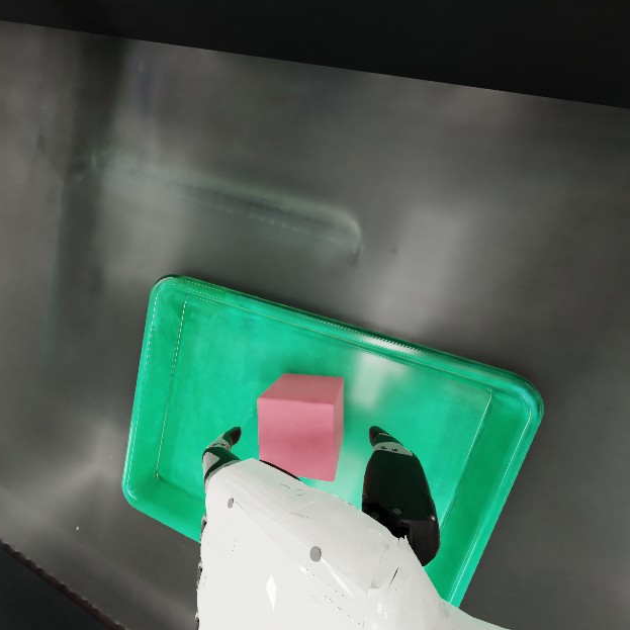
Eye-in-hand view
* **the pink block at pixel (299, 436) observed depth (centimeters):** 17.9
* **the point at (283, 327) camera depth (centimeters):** 23.6
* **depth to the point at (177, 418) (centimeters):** 27.6
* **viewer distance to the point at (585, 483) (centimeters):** 19.4
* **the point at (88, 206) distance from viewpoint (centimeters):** 28.0
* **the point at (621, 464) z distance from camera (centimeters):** 18.7
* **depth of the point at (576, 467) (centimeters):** 19.4
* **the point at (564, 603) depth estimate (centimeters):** 20.5
